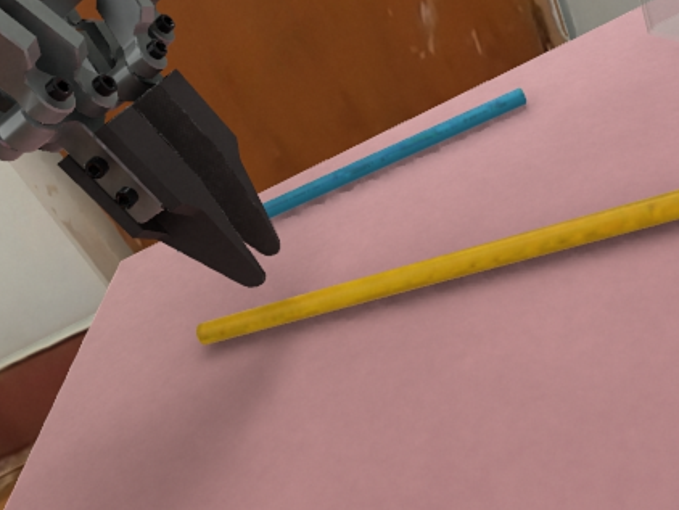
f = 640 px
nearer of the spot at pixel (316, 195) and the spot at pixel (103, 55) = spot at pixel (103, 55)
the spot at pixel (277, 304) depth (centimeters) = 20.3
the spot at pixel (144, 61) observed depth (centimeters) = 17.6
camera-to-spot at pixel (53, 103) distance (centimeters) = 14.4
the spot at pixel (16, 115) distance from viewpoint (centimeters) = 14.6
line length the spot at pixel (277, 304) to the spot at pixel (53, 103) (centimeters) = 8.8
